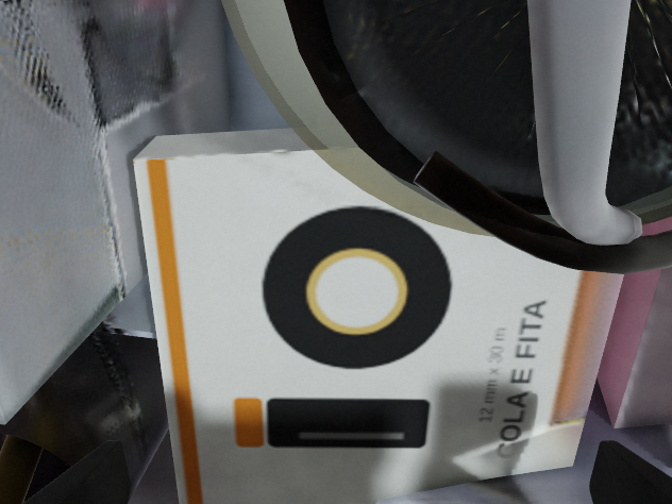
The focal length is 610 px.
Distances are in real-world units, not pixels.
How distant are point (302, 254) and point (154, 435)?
98 mm

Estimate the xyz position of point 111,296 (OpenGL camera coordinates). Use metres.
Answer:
(-0.056, -0.011, -0.152)

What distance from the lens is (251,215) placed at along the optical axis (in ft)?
0.42

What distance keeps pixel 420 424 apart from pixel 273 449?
0.04 meters

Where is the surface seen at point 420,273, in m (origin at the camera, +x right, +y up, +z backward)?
(0.019, -0.005, -0.134)

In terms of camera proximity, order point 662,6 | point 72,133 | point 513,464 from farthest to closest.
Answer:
point 513,464
point 72,133
point 662,6

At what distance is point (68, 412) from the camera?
6.64 inches

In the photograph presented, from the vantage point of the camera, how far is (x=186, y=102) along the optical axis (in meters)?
0.18

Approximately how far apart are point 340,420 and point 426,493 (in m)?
0.03

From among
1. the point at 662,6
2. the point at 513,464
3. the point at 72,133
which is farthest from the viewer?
the point at 513,464

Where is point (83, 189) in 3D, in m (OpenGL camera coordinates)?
(-0.056, 0.014, -0.135)

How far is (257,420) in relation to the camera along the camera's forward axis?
0.500 feet

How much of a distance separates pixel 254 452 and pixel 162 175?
0.08 m

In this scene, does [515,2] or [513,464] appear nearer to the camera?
[515,2]

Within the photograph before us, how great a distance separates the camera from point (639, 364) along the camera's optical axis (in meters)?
0.16

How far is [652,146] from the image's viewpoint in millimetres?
70

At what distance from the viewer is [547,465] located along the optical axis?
0.16m

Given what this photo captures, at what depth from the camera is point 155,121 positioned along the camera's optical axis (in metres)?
0.17

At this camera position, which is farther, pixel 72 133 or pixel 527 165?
pixel 72 133

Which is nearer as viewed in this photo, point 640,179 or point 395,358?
point 640,179

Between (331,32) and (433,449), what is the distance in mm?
121

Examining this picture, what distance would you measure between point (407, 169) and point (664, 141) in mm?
29

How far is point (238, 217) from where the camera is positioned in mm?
128
